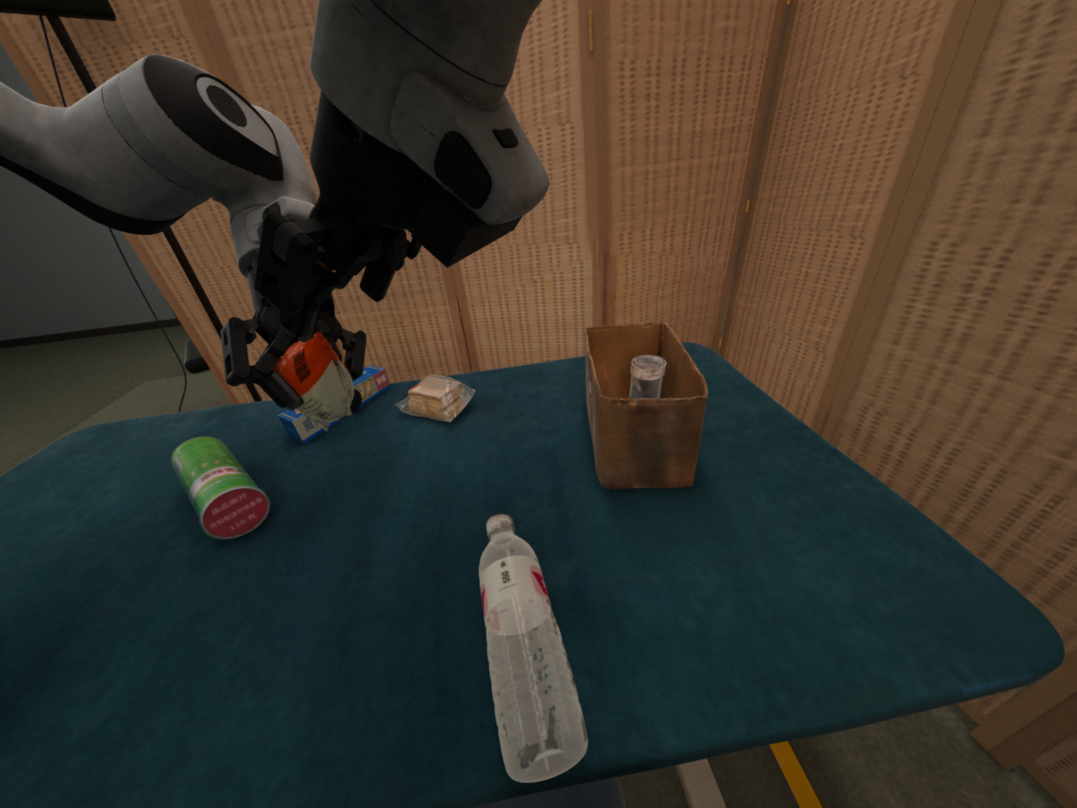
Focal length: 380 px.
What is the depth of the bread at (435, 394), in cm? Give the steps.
Actual span ~ 8.6 cm
Opposite edges: (431, 418), (439, 375)
Span in pixels = sqrt((439 - 431)**2 + (418 - 375)**2) = 44 px
Distance = focal length * actual span / span in pixels = 380 * 8.6 / 44 = 74.3 cm
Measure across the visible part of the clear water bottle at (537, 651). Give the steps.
Actual span ~ 6.3 cm
Opposite edges: (488, 661), (564, 646)
Span in pixels = sqrt((564 - 488)**2 + (661 - 646)**2) = 77 px
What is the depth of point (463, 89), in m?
0.18
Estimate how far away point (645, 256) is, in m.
1.10
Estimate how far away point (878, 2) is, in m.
0.72
